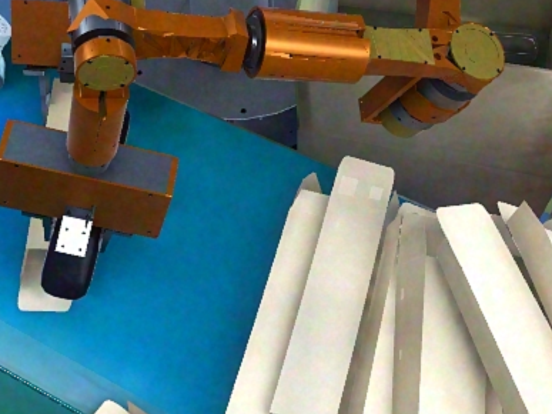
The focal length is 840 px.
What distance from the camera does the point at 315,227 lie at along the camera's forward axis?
982 mm

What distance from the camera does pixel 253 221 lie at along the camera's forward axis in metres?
1.064

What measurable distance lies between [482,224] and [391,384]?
17.8cm

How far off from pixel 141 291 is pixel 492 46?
505 millimetres

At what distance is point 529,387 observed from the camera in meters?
0.735

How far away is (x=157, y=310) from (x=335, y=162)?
39.0cm

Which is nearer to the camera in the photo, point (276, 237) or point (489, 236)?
point (489, 236)

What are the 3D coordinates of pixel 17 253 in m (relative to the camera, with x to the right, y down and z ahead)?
(-0.323, 0.058, 1.047)

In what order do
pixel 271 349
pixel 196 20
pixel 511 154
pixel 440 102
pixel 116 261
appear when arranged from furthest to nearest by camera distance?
pixel 511 154
pixel 116 261
pixel 271 349
pixel 440 102
pixel 196 20

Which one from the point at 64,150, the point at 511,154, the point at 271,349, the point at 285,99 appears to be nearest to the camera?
the point at 64,150

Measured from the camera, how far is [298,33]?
0.673 metres

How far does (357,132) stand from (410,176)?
4.92 inches

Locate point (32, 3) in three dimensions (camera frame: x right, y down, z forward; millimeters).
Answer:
(-306, -255, 1041)

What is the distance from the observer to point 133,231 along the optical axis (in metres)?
0.802

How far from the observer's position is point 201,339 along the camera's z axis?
3.241 ft

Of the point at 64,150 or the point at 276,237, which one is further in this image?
the point at 276,237

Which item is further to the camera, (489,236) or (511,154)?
(511,154)

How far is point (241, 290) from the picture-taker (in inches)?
40.06

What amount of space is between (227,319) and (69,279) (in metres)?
0.218

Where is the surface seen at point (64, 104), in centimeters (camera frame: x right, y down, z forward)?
(-28.0, -13.5, 110.4)

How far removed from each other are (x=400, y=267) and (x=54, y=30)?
52.9 centimetres

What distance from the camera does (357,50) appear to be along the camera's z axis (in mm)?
693

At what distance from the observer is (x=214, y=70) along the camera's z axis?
5.838ft
